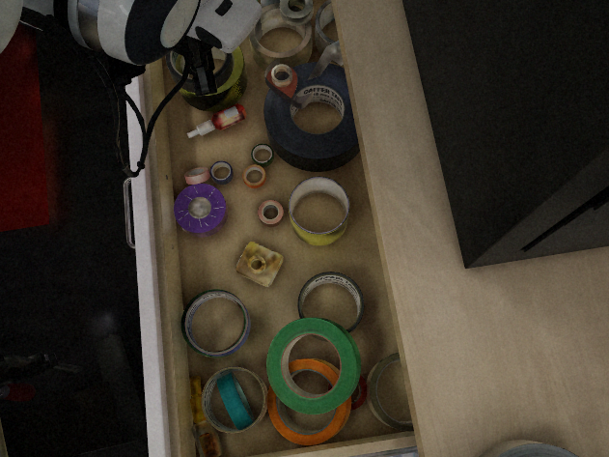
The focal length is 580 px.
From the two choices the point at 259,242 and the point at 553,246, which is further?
the point at 259,242

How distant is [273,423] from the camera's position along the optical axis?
2.437ft

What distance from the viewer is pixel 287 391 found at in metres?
0.721

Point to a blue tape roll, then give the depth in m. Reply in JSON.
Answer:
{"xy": [198, 300], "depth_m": 0.763}

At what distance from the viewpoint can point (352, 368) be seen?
701mm

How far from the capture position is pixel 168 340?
0.717 meters

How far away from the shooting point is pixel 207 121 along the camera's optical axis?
874 millimetres

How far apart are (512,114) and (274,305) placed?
450mm

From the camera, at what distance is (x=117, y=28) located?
49.9cm

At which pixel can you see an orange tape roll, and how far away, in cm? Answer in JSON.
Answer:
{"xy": [282, 415], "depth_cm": 74.7}

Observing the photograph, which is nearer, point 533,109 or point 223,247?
point 533,109

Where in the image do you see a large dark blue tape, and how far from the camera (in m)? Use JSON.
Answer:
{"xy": [328, 150], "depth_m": 0.823}

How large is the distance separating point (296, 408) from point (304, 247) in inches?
8.93

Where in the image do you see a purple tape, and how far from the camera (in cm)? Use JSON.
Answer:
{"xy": [193, 214], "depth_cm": 82.5}

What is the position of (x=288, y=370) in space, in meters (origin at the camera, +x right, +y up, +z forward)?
(-0.021, -0.181, 0.745)

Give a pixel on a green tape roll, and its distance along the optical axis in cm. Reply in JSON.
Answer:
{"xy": [332, 331], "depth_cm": 71.4}

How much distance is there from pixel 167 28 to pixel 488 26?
27.9 centimetres

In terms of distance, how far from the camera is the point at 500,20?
463mm

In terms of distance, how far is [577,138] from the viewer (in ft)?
1.224

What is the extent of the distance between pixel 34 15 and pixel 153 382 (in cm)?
40.8

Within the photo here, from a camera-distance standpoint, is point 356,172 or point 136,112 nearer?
point 136,112

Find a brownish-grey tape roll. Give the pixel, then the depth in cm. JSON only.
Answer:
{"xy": [381, 417], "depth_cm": 71.5}

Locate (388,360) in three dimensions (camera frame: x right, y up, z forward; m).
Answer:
(0.105, -0.166, 0.734)
